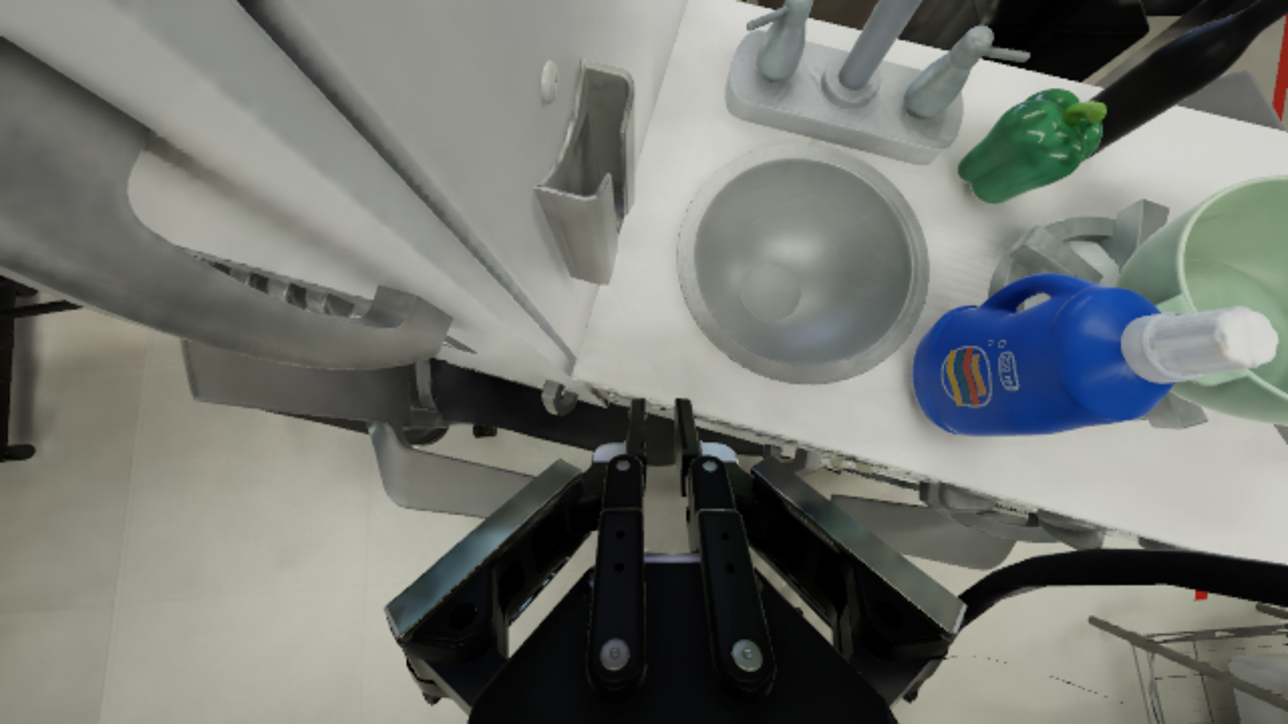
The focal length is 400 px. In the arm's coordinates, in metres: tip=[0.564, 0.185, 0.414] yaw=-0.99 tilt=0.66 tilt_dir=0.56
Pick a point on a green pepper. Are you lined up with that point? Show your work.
Green pepper: at (1029, 157)
Going straight down, the gripper lands at: (643, 427)
Offset right in the image: about 0.209 m
Offset up in the image: about 0.145 m
Image right, in the arm's axes = (cos(yaw), sin(yaw)) = (cos(-0.99), sin(-0.99)) = (0.549, -0.836)
Image up, in the arm's axes = (-sin(yaw), cos(yaw)) = (0.836, 0.549)
Move = offset right * image right + offset up * image up = 0.209 * (0.549, -0.836) + 0.145 * (0.836, 0.549) = (0.236, -0.095) m
New position = tip + move = (0.564, 0.185) + (0.236, -0.095) = (0.800, 0.090) m
Distance to move = sqrt(0.236^2 + (-0.095)^2) = 0.254 m
Lined up (within 0.02 m)? 0.254 >= 0.02, so no
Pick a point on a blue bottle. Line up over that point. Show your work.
Blue bottle: at (1009, 371)
Going straight down, the gripper lands at: (643, 427)
Offset right in the image: about 0.158 m
Offset up in the image: about 0.021 m
Image right, in the arm's axes = (cos(yaw), sin(yaw)) = (cos(-0.99), sin(-0.99)) = (0.549, -0.836)
Image up, in the arm's axes = (-sin(yaw), cos(yaw)) = (0.836, 0.549)
Move = offset right * image right + offset up * image up = 0.158 * (0.549, -0.836) + 0.021 * (0.836, 0.549) = (0.104, -0.121) m
New position = tip + move = (0.564, 0.185) + (0.104, -0.121) = (0.668, 0.064) m
Distance to move = sqrt(0.104^2 + (-0.121)^2) = 0.160 m
Lined up already (within 0.02 m)? 0.160 >= 0.02, so no
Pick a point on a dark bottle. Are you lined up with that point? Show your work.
Dark bottle: at (1144, 91)
Going straight down, the gripper lands at: (643, 427)
Offset right in the image: about 0.274 m
Offset up in the image: about 0.182 m
Image right, in the arm's axes = (cos(yaw), sin(yaw)) = (cos(-0.99), sin(-0.99)) = (0.549, -0.836)
Image up, in the arm's axes = (-sin(yaw), cos(yaw)) = (0.836, 0.549)
Move = offset right * image right + offset up * image up = 0.274 * (0.549, -0.836) + 0.182 * (0.836, 0.549) = (0.303, -0.129) m
New position = tip + move = (0.564, 0.185) + (0.303, -0.129) = (0.867, 0.056) m
Distance to move = sqrt(0.303^2 + (-0.129)^2) = 0.329 m
Lined up (within 0.02 m)? 0.329 >= 0.02, so no
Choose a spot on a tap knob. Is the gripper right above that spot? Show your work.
Tap knob: at (936, 95)
Going straight down, the gripper lands at: (643, 427)
Offset right in the image: about 0.170 m
Offset up in the image: about 0.193 m
Image right, in the arm's axes = (cos(yaw), sin(yaw)) = (cos(-0.99), sin(-0.99)) = (0.549, -0.836)
Image up, in the arm's axes = (-sin(yaw), cos(yaw)) = (0.836, 0.549)
Move = offset right * image right + offset up * image up = 0.170 * (0.549, -0.836) + 0.193 * (0.836, 0.549) = (0.255, -0.036) m
New position = tip + move = (0.564, 0.185) + (0.255, -0.036) = (0.819, 0.149) m
Distance to move = sqrt(0.255^2 + (-0.036)^2) = 0.258 m
Lined up (within 0.02 m)? 0.258 >= 0.02, so no
